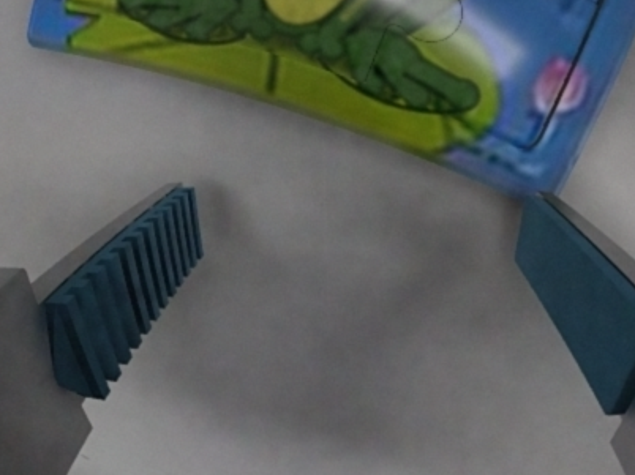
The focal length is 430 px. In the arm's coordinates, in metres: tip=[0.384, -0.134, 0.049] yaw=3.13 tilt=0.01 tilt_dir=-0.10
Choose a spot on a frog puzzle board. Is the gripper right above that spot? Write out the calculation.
Frog puzzle board: pixel (522, 169)
Where the gripper would land: (360, 193)
Offset right in the image ≈ 0.039 m
Offset up in the image ≈ 0.009 m
Image right, in the arm's axes = (cos(yaw), sin(yaw)) = (cos(3.13), sin(3.13)) = (-1.000, 0.012)
Image up, in the arm's axes = (-sin(yaw), cos(yaw)) = (-0.012, -1.000)
Move = offset right · image right + offset up · image up = 0.039 · (-1.000, 0.012) + 0.009 · (-0.012, -1.000) = (-0.039, -0.009) m
New position = tip + move = (0.384, -0.134) + (-0.039, -0.009) = (0.345, -0.143) m
Distance to move = √((-0.039)² + (-0.009)²) = 0.040 m
Lined up (within 0.02 m)? 0.040 ≥ 0.02, so no
